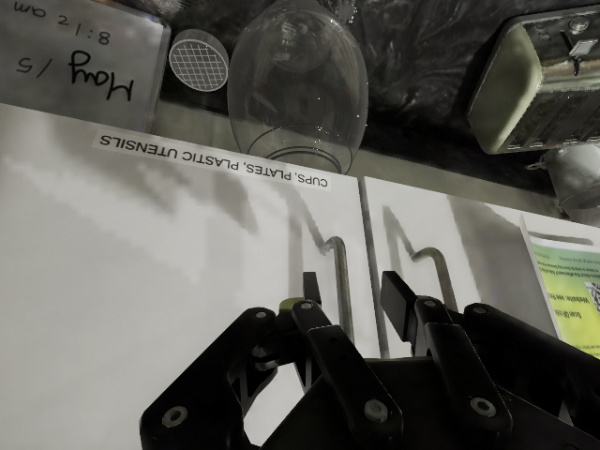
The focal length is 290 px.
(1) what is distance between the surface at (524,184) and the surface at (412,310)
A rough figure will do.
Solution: about 108 centimeters
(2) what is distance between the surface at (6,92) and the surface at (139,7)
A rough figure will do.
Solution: about 27 centimeters
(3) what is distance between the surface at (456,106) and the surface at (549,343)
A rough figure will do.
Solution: about 83 centimeters
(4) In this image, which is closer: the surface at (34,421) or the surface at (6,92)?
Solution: the surface at (34,421)
